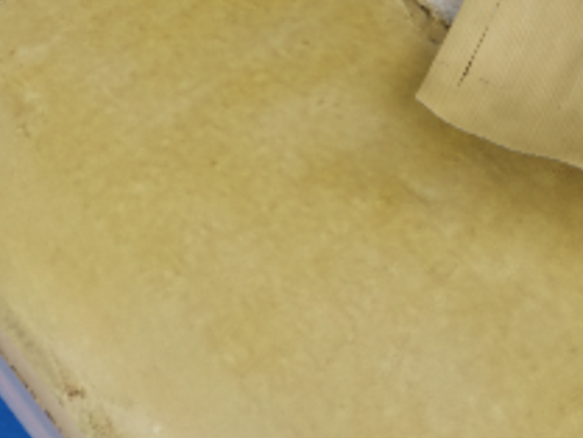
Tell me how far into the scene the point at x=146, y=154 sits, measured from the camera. roughly 21.1 centimeters
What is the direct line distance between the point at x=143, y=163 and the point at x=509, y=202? roughly 5.2 centimeters
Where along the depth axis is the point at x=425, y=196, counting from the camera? roughly 20.3 centimeters
